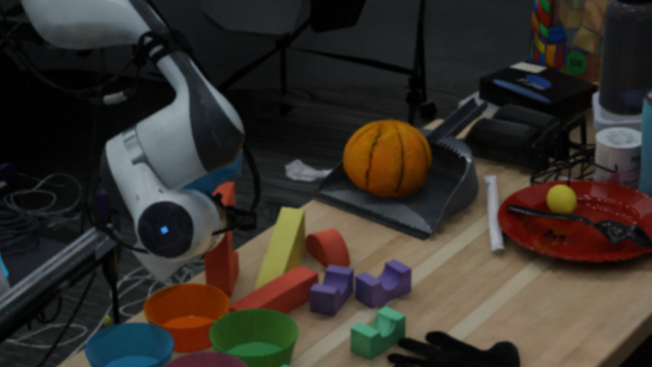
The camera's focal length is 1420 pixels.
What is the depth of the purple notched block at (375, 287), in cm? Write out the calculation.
Physical size ~ 8.6 cm
Opposite edges: (355, 296), (410, 272)
Size in the image = sqrt((410 - 355)**2 + (296 - 272)**2) = 60 px
Depth = focal length * physical size / size in the image = 1420 * 8.6 / 60 = 203.5 cm
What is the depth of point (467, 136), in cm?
241.1
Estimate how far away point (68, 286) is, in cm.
235.8
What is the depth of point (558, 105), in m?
2.453
